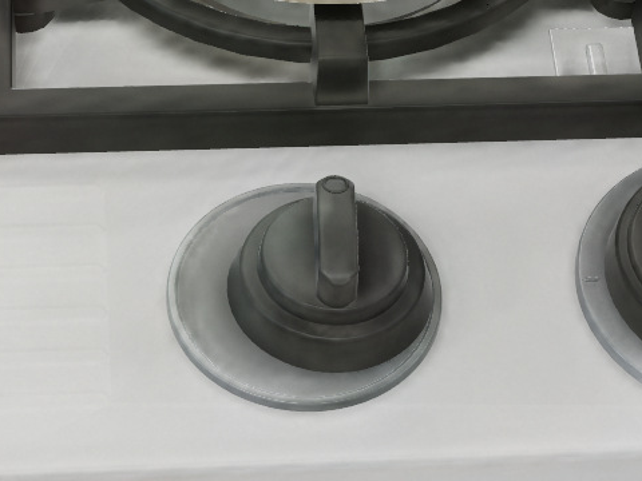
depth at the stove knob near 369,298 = 47 cm.
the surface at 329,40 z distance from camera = 50 cm.
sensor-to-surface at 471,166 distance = 51 cm.
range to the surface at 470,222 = 50 cm.
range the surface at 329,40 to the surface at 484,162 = 4 cm.
